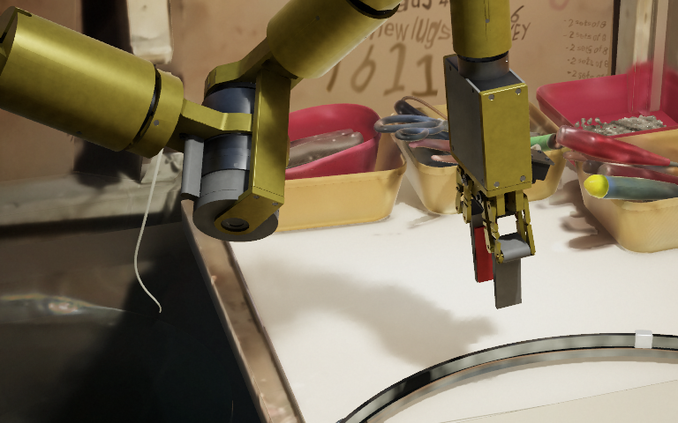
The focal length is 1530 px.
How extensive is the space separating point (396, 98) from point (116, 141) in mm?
652

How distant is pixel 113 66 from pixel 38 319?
0.69 m

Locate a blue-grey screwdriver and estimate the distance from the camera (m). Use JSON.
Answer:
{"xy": [606, 189], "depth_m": 1.529}

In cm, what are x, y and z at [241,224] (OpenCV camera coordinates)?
(-8.4, 1.1, 131.7)

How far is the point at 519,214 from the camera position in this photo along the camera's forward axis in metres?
1.30

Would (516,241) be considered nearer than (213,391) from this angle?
Yes

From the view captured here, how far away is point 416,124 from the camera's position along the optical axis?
5.449ft

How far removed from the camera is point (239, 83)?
1.35 metres

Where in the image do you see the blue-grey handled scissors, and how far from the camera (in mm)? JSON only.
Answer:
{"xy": [425, 125], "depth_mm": 1671}

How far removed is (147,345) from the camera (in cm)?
180.9

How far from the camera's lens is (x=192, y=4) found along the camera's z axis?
1745mm

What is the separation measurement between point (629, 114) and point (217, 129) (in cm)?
73.2

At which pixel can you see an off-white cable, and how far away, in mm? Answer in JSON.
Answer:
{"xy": [140, 234], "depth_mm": 1709}

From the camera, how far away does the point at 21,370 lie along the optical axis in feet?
5.78

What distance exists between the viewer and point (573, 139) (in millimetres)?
1617

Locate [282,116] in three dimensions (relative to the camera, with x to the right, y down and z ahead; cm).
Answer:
(-4.9, -8.2, 131.7)

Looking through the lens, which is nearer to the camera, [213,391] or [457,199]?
[457,199]

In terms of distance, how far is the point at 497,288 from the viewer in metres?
1.32

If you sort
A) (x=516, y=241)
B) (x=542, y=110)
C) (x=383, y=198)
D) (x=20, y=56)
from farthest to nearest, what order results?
(x=542, y=110) → (x=383, y=198) → (x=516, y=241) → (x=20, y=56)

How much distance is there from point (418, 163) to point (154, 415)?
399 millimetres
